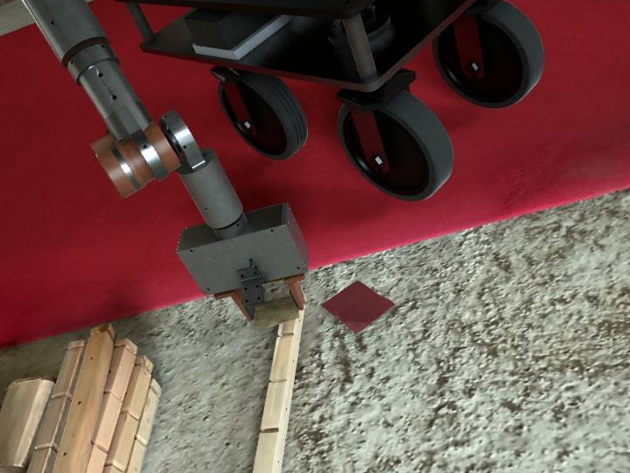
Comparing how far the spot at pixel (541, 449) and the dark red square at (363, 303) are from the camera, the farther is the dark red square at (363, 303).
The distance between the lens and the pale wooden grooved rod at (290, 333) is 87.2 cm.
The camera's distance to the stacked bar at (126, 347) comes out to 88.5 cm.
